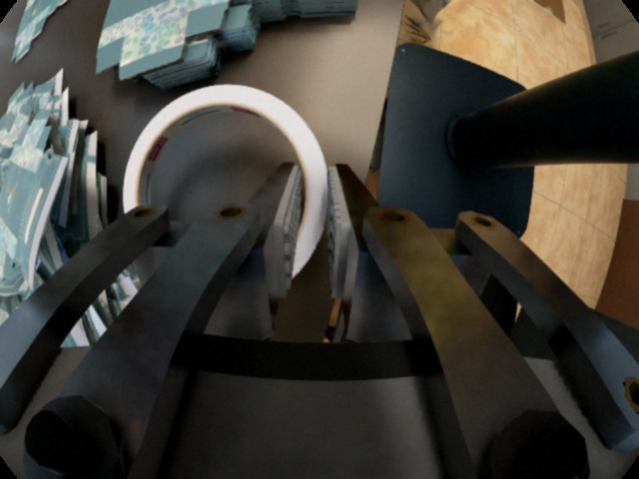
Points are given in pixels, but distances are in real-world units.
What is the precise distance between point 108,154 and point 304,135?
0.513ft

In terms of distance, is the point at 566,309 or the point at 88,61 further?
the point at 88,61

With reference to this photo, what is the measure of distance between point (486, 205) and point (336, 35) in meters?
0.708

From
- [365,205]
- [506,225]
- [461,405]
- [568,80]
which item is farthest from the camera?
[506,225]

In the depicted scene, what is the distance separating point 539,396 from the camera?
0.015 m

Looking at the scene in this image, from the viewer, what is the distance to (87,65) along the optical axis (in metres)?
0.127

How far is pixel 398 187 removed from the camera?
2.135ft

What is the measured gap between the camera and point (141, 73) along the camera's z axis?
4.27 inches

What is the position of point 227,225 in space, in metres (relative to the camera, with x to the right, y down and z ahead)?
(-0.015, -0.002, 0.042)

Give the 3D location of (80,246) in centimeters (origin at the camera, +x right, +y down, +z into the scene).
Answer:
(-17.8, 0.6, 14.1)

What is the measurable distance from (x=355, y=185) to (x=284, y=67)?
0.363 ft

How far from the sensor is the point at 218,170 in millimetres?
149

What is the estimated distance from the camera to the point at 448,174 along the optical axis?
0.644 metres

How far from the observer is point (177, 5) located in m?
0.098

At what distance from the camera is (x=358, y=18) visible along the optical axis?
5.12 inches

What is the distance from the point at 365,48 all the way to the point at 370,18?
27mm

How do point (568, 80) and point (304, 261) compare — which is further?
point (568, 80)
